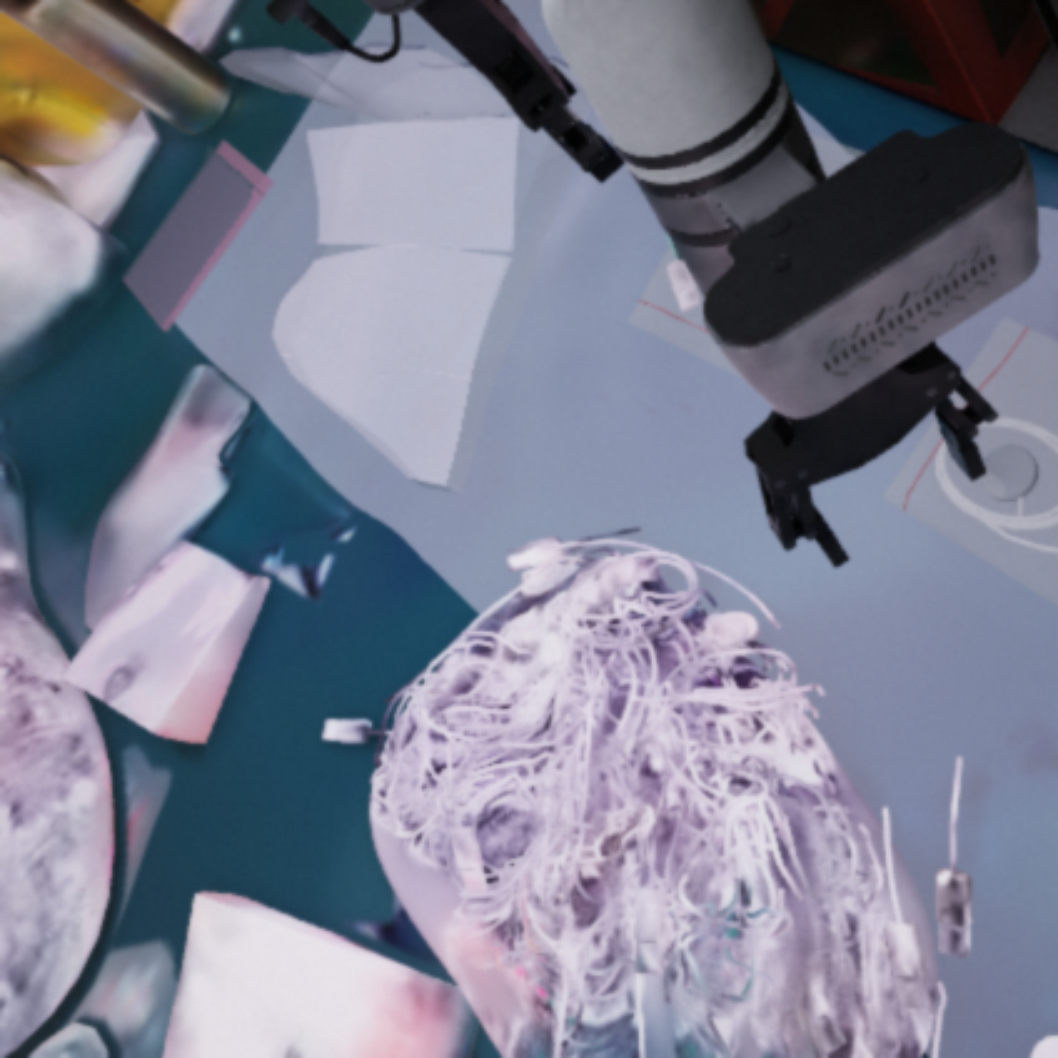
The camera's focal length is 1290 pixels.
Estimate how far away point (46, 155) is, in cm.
119.4
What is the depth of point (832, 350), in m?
0.358
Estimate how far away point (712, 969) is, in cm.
52.3
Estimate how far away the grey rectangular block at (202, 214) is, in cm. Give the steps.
Real size ≈ 14.8 cm
Edge pixels: (141, 301), (244, 157)
Apparent size = √((244 - 141)² + (301 - 157)²) = 177 px
Depth = focal length · real size / apparent size = 1290 · 14.8 / 177 = 107.9 cm
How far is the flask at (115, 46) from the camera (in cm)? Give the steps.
Real size ≈ 6.4 cm
Edge pixels: (97, 74), (140, 10)
Apparent size = √((140 - 97)² + (74 - 10)²) = 77 px
Depth = focal length · real size / apparent size = 1290 · 6.4 / 77 = 107.2 cm
